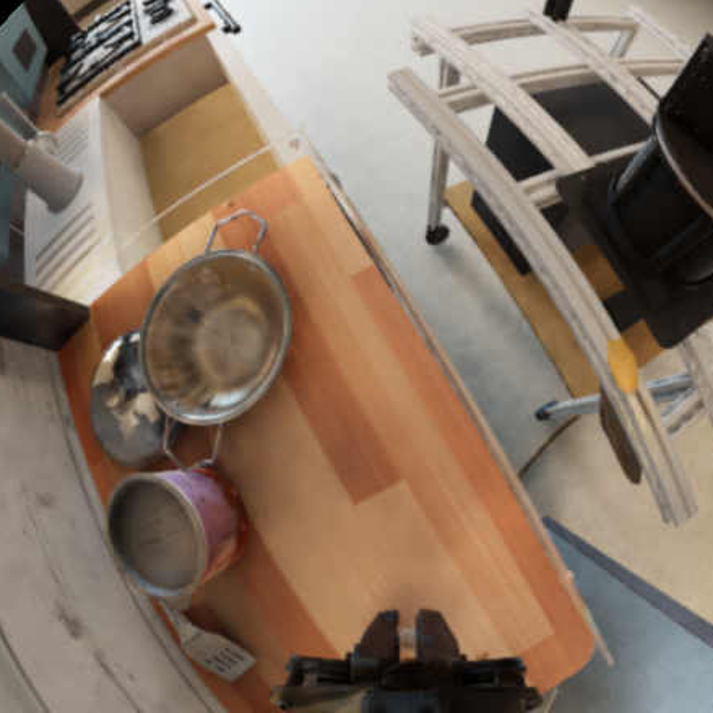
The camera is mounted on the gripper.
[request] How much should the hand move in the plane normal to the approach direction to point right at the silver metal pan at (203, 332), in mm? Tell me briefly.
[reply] Move 125 mm left and 160 mm up.
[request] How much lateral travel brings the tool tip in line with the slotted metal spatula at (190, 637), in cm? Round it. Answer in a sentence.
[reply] To be in line with the slotted metal spatula at (190, 637), the fingertips should slide 13 cm left.
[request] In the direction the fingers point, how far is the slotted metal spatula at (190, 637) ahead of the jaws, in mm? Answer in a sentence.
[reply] Looking down the gripper's axis, the fingertips are behind the slotted metal spatula at (190, 637) by 6 mm.
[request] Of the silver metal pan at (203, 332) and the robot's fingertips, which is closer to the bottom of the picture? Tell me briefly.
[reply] The robot's fingertips are nearer the bottom of the picture than the silver metal pan at (203, 332).
